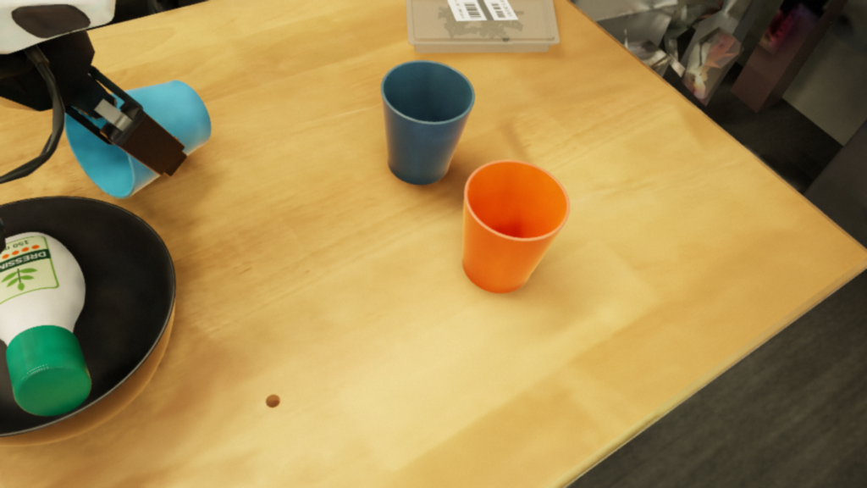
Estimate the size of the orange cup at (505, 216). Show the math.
Real size ≈ 10.3 cm
Edge pixels: (467, 276), (538, 167)
Size in the image = √((538 − 467)² + (276 − 167)²) = 130 px
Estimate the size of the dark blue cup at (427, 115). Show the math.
Real size ≈ 10.6 cm
Edge pixels: (427, 60), (427, 184)
Size in the image = 184 − 60 = 124 px
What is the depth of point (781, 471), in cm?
126.0
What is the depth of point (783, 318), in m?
0.550
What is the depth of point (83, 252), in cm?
48.1
